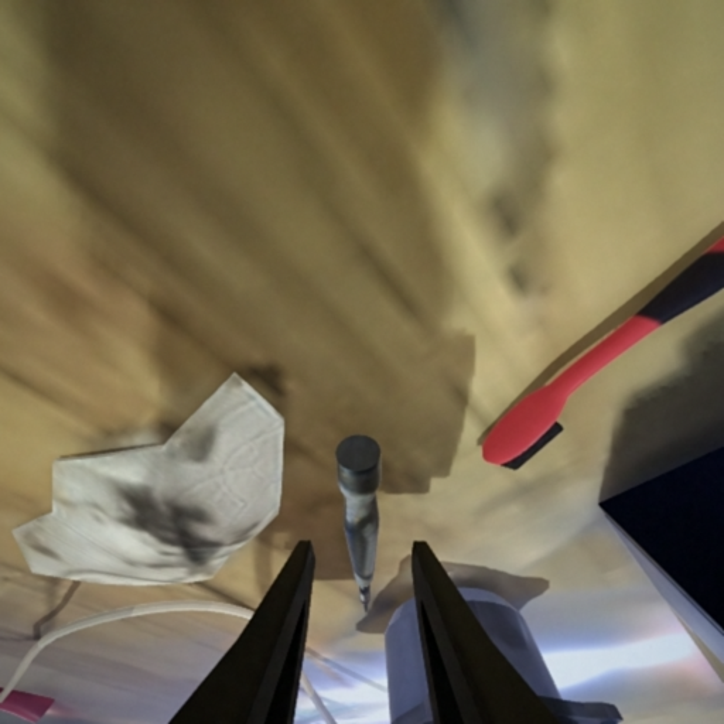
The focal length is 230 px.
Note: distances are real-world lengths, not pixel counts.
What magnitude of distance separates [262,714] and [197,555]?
0.09 metres

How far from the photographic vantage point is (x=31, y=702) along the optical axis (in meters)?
0.20

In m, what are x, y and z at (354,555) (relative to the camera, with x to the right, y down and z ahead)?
(-0.004, 0.090, 0.106)

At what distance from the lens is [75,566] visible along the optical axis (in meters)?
0.12

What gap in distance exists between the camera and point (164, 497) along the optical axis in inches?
3.61

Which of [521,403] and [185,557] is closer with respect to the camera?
[521,403]

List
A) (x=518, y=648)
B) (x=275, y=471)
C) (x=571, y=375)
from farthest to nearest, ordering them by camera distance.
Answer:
(x=518, y=648)
(x=275, y=471)
(x=571, y=375)

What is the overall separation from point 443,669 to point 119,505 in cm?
12.9

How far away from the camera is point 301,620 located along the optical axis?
6.9 cm

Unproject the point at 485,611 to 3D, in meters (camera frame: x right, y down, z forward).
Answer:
(0.069, 0.140, 0.127)

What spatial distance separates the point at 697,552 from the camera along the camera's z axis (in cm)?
8.5

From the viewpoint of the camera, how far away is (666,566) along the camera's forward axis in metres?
0.09

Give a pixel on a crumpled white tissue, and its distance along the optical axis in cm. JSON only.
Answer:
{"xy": [212, 488], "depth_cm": 9.1}

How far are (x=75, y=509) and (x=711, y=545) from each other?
25.5 centimetres

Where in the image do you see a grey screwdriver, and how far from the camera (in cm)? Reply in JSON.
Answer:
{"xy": [362, 547], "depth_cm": 10.0}

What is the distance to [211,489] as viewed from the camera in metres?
0.09

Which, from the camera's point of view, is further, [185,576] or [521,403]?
[185,576]

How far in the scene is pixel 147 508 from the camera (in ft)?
0.31

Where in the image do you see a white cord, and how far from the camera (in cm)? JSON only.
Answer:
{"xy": [249, 614], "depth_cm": 14.3}

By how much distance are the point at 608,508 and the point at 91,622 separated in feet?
0.84
